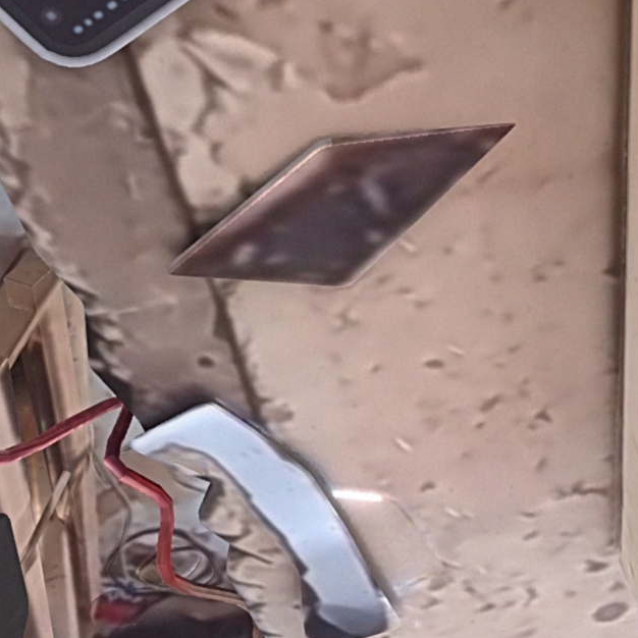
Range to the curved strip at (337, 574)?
~48.8 cm
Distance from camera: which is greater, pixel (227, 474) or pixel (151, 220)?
Pixel (227, 474)
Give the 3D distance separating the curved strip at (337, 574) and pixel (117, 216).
~23.0 cm
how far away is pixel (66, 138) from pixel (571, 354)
~21.0 cm
